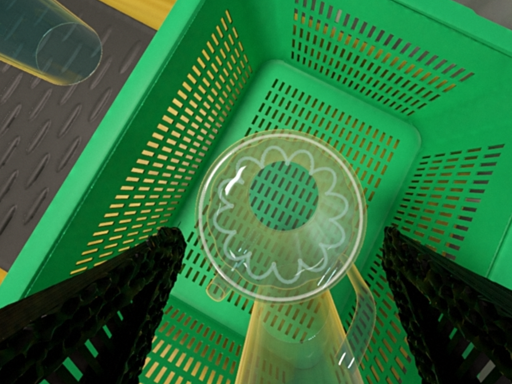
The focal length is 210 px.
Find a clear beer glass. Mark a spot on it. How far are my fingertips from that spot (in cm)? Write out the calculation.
Where the fingertips would meet: pixel (281, 239), depth ~ 9.6 cm
Clear beer glass: pixel (279, 230), depth ~ 8.5 cm
Ahead = object depth - fingertip depth = 8.5 - 9.6 = -1.1 cm
Right of the fingertips ~ -0.1 cm
Down from the fingertips ~ -0.7 cm
Total distance = sqrt(ahead**2 + right**2 + down**2) = sqrt((-1.1)**2 + (-0.1)**2 + (-0.7)**2) = 1.3 cm
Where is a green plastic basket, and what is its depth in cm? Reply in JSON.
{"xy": [479, 111], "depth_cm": 16.9}
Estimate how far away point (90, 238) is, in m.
0.142
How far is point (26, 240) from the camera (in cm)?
21.9
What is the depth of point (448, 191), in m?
0.168
